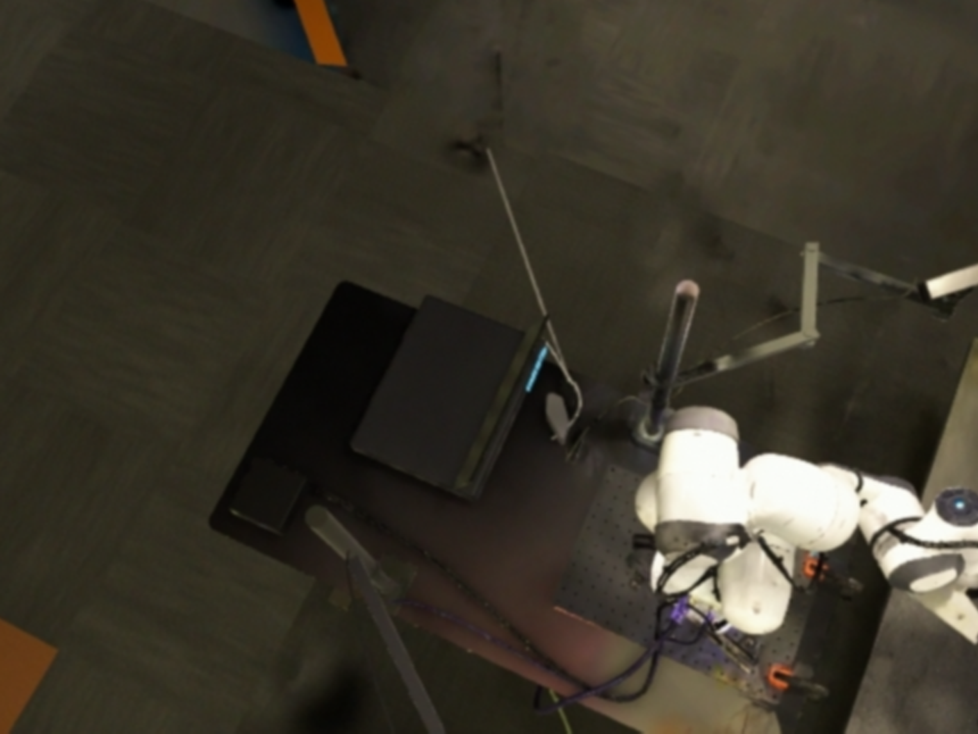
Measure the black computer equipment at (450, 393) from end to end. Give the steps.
Physical size ≈ 36.4 cm
Edge pixels: (412, 475), (487, 316)
Size in pixels = √((487 − 412)² + (475 − 316)²) = 176 px
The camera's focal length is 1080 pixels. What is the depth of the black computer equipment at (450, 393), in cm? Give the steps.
Depth = focal length × physical size ÷ size in pixels = 1080 × 36.4 ÷ 176 = 223.4 cm
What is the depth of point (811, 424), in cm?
320.1
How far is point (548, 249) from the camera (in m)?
3.473
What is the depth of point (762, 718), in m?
1.986
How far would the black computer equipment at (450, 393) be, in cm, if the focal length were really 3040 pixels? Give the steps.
Depth = focal length × physical size ÷ size in pixels = 3040 × 36.4 ÷ 176 = 628.7 cm
